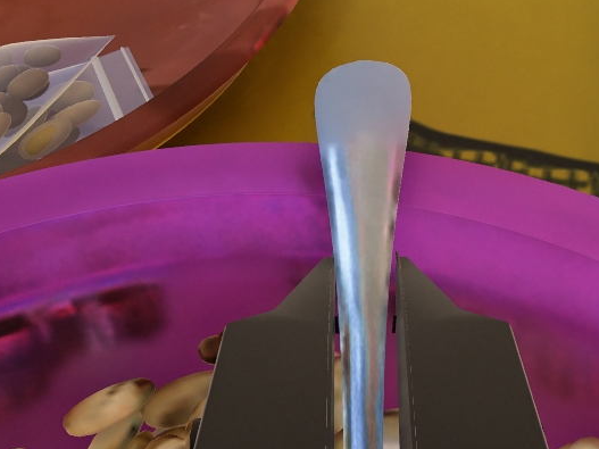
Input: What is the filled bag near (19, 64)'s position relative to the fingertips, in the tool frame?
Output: left 3.8 inches, up 0.2 inches and forward 4.7 inches
